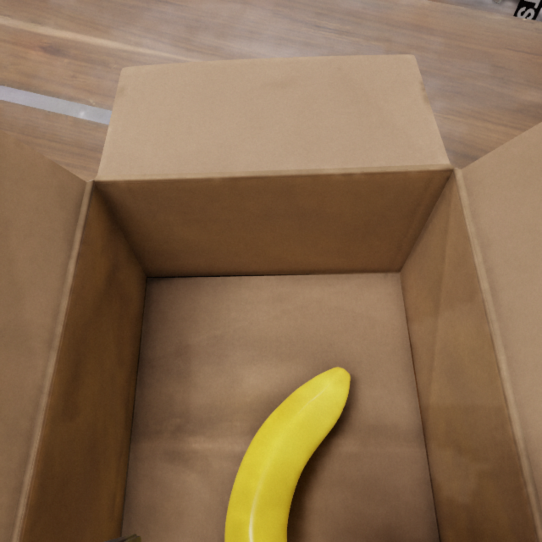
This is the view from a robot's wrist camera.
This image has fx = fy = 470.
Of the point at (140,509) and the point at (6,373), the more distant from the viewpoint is the point at (140,509).
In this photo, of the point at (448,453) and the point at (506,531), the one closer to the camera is the point at (506,531).
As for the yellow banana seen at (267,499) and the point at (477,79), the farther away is the point at (477,79).
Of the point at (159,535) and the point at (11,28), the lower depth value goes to the point at (159,535).
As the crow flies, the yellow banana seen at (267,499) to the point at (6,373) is one hundred sixty-two millimetres.
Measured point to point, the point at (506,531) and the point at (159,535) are two hundred three millimetres apart.
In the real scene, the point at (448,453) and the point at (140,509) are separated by one hundred ninety-seven millimetres, point to point.
